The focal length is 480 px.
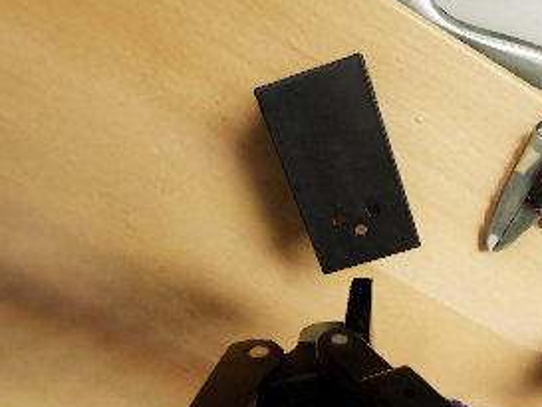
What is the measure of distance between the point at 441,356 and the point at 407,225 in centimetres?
10.3

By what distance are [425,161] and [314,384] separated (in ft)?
0.50

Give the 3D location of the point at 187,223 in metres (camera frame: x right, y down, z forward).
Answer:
(-0.040, 0.011, 0.266)

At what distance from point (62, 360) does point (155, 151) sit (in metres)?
0.14

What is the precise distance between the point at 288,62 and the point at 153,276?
0.13 metres

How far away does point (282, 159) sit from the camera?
20.0cm

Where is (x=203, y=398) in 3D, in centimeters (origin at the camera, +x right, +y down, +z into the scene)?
(-1.2, 3.8, 9.7)

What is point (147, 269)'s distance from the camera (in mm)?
277

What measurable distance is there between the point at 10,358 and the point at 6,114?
13.8 cm

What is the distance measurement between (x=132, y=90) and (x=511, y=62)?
23.2 centimetres

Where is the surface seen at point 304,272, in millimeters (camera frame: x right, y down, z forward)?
(20, 37, 258)

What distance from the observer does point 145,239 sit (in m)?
0.27

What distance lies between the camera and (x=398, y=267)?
0.25m

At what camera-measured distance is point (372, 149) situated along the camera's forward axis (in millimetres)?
191

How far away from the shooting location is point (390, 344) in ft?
0.84

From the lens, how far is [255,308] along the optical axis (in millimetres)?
270

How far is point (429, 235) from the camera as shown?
0.24 m

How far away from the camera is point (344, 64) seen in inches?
7.34
